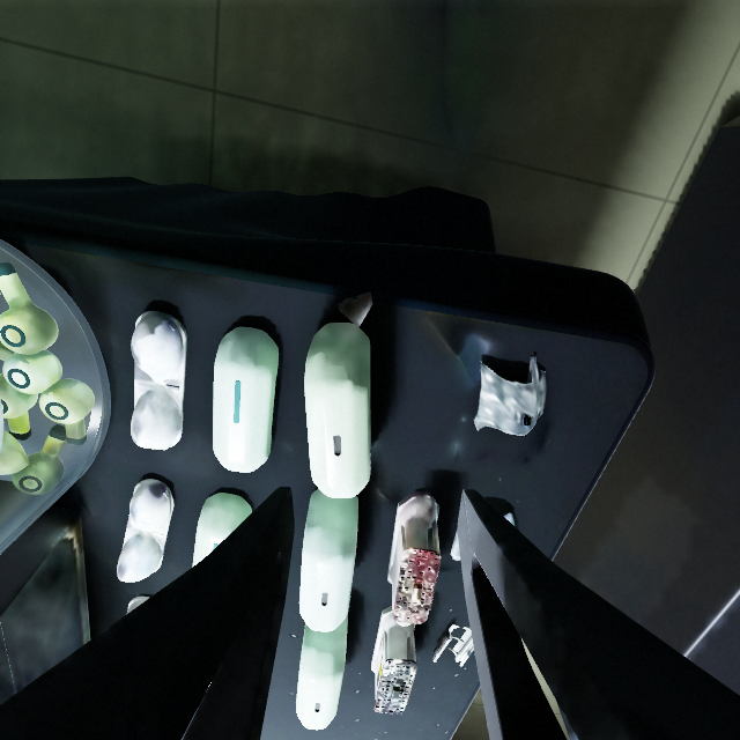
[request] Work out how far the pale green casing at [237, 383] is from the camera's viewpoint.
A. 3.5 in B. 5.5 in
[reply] B. 5.5 in
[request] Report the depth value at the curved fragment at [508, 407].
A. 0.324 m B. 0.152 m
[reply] B. 0.152 m
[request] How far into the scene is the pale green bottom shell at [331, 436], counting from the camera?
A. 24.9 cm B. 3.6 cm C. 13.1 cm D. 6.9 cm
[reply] C. 13.1 cm
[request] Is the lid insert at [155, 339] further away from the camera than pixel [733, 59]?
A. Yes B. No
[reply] B. No
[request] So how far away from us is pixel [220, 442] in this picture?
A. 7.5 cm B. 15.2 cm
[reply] B. 15.2 cm
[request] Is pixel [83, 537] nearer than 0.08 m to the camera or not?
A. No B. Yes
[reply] A. No
